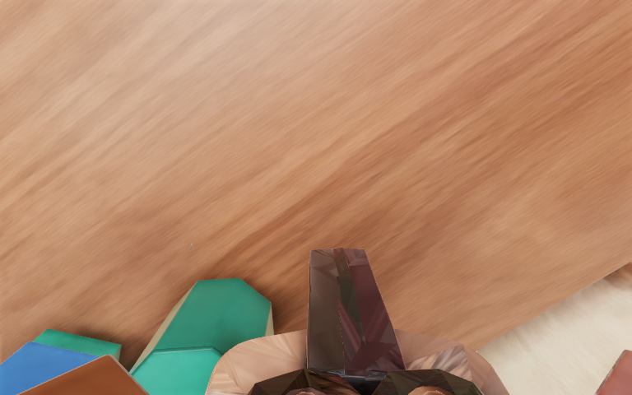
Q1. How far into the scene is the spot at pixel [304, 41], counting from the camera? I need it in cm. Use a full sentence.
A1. As far as I can tell, the spot at pixel [304, 41] is 11.2 cm from the camera.

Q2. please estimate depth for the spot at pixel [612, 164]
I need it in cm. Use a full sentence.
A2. The z-distance from the camera to the spot at pixel [612, 164] is 12.4 cm.

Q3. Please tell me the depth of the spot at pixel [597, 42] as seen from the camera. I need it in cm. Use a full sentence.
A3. From where the picture was taken, the spot at pixel [597, 42] is about 11.4 cm away.

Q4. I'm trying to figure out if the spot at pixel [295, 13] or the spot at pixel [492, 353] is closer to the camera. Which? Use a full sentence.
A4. In the depth comparison of the spot at pixel [295, 13] and the spot at pixel [492, 353], the closer one is the spot at pixel [295, 13].

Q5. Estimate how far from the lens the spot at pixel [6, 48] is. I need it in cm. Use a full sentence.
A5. In this image, the depth of the spot at pixel [6, 48] is roughly 11.0 cm.

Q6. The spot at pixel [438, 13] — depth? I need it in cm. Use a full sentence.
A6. The estimated depth of the spot at pixel [438, 13] from the camera is 11.1 cm.

